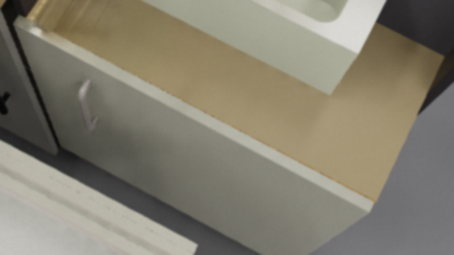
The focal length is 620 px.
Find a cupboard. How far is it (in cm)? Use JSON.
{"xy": [237, 184], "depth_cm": 80.4}
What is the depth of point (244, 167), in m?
0.738
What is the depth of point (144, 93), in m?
0.692
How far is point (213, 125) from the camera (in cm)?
68.4
